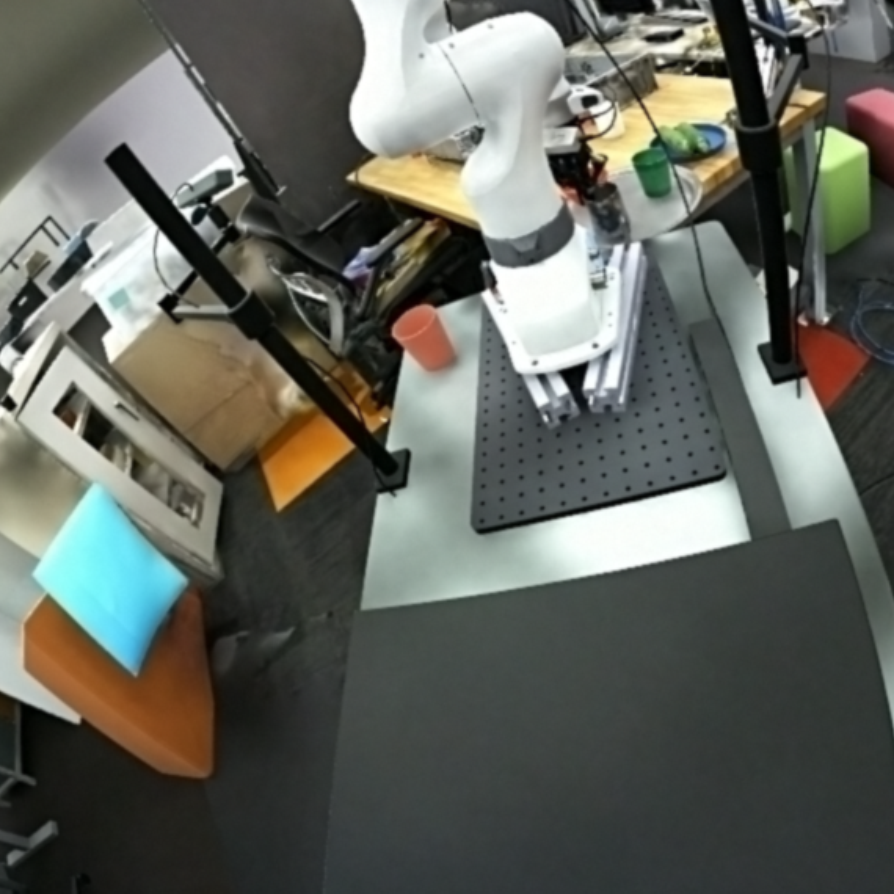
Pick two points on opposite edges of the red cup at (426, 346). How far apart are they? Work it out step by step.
Real size ≈ 11.0 cm
Edge pixels: (408, 310), (437, 369)
Size in pixels = √((437 − 408)² + (369 − 310)²) = 66 px
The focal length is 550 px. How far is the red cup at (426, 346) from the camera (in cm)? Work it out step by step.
Depth = focal length × real size ÷ size in pixels = 550 × 11.0 ÷ 66 = 91.7 cm
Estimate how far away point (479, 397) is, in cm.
79.0
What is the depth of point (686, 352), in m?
0.677
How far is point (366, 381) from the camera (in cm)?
241.1
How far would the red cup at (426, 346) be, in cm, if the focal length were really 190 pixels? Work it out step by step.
Depth = focal length × real size ÷ size in pixels = 190 × 11.0 ÷ 66 = 31.7 cm
